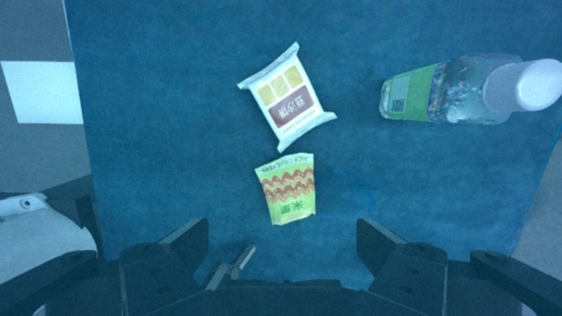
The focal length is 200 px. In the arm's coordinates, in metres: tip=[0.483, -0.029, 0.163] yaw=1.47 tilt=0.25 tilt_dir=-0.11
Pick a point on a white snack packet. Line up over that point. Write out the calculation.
White snack packet: at (292, 107)
Going straight down, the gripper lands at: (281, 159)
Offset right in the image ≈ 0.015 m
Offset up in the image ≈ 0.073 m
Image right, in the arm's axes = (cos(yaw), sin(yaw)) = (cos(1.47), sin(1.47)) = (0.101, 0.995)
Image up, in the arm's axes = (-sin(yaw), cos(yaw)) = (-0.995, 0.101)
Move = offset right × image right + offset up × image up = 0.015 × (0.101, 0.995) + 0.073 × (-0.995, 0.101) = (-0.071, 0.022) m
Goal = tip + move = (0.483, -0.029) + (-0.071, 0.022) = (0.412, -0.007) m
Distance to move = √((-0.071)² + 0.022²) = 0.074 m
Lined up to begin with (within 0.02 m)? 0.074 ≥ 0.02, so no
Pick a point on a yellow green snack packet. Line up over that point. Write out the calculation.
Yellow green snack packet: at (276, 180)
Going straight down, the gripper lands at: (281, 159)
Offset right in the image ≈ -0.008 m
Offset up in the image ≈ -0.030 m
Image right, in the arm's axes = (cos(yaw), sin(yaw)) = (cos(1.47), sin(1.47)) = (0.101, 0.995)
Image up, in the arm's axes = (-sin(yaw), cos(yaw)) = (-0.995, 0.101)
Move = offset right × image right + offset up × image up = -0.008 × (0.101, 0.995) + (-0.030) × (-0.995, 0.101) = (0.029, -0.011) m
Goal = tip + move = (0.483, -0.029) + (0.029, -0.011) = (0.512, -0.040) m
Distance to move = √(0.029² + (-0.011)²) = 0.031 m
Lined up to begin with (within 0.02 m)? 0.031 ≥ 0.02, so no
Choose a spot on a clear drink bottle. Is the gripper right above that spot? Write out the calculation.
Clear drink bottle: at (414, 93)
Going straight down, the gripper lands at: (281, 159)
Offset right in the image ≈ 0.140 m
Offset up in the image ≈ 0.088 m
Image right, in the arm's axes = (cos(yaw), sin(yaw)) = (cos(1.47), sin(1.47)) = (0.101, 0.995)
Image up, in the arm's axes = (-sin(yaw), cos(yaw)) = (-0.995, 0.101)
Move = offset right × image right + offset up × image up = 0.140 × (0.101, 0.995) + 0.088 × (-0.995, 0.101) = (-0.073, 0.148) m
Goal = tip + move = (0.483, -0.029) + (-0.073, 0.148) = (0.410, 0.119) m
Distance to move = √((-0.073)² + 0.148²) = 0.165 m
Lined up (within 0.02 m)? 0.165 ≥ 0.02, so no
